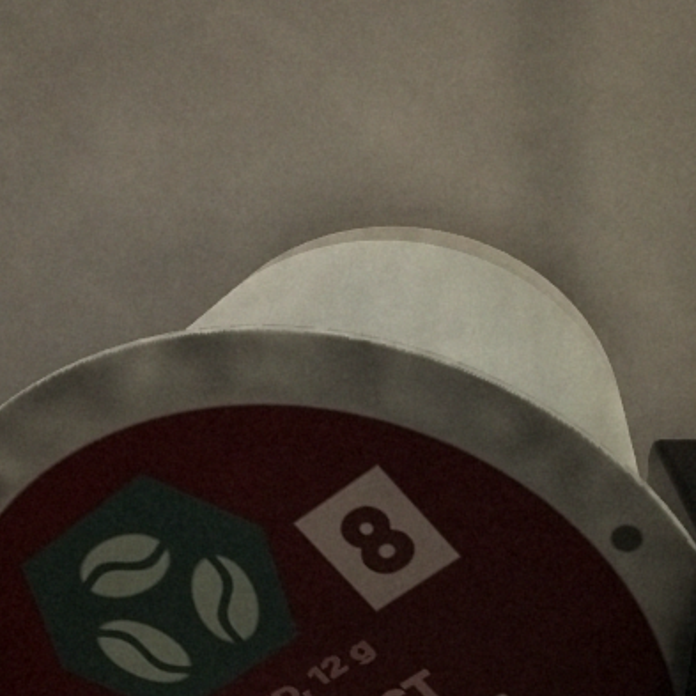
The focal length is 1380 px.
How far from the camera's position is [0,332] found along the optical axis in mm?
148

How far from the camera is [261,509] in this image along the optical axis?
0.07 metres

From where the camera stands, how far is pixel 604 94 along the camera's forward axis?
0.13 m

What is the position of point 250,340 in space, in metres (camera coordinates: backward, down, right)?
(-0.069, 0.000, -0.005)

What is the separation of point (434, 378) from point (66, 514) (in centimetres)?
2.2

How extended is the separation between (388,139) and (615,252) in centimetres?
2.4

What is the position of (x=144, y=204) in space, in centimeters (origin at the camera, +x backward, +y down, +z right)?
(-14.0, -1.4, -2.0)

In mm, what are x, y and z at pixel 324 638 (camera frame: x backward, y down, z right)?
(-75, 16, -1)

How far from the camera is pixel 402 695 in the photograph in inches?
2.96

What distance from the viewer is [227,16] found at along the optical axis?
0.13m

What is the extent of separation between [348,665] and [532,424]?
0.70 inches

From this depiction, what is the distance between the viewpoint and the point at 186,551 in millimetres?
74

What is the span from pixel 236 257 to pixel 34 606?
67 mm

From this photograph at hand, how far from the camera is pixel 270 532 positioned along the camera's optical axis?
73 mm

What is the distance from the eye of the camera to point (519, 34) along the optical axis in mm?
129

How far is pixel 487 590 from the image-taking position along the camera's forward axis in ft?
0.24

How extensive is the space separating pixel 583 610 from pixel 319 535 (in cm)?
1.4

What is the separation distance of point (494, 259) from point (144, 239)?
0.05m
